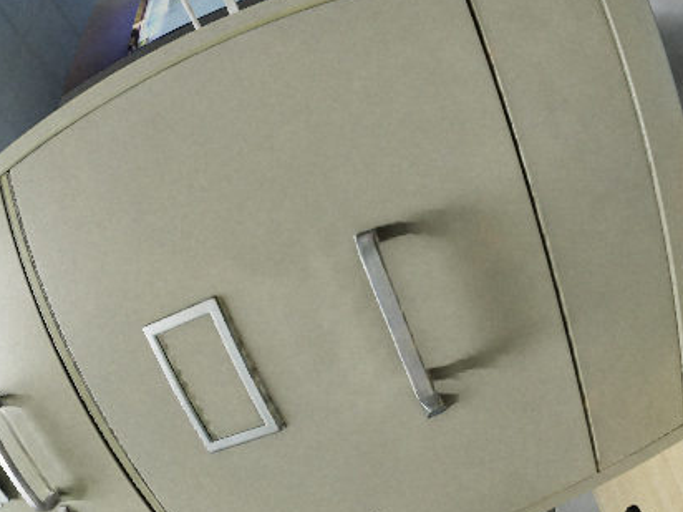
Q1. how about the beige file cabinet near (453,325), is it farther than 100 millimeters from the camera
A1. yes

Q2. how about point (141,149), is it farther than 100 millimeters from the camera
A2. yes

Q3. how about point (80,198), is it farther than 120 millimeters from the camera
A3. yes

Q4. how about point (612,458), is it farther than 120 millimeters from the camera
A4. yes

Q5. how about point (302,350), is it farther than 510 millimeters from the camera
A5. no

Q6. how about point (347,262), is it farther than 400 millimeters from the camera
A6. no

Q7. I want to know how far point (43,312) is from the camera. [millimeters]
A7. 254

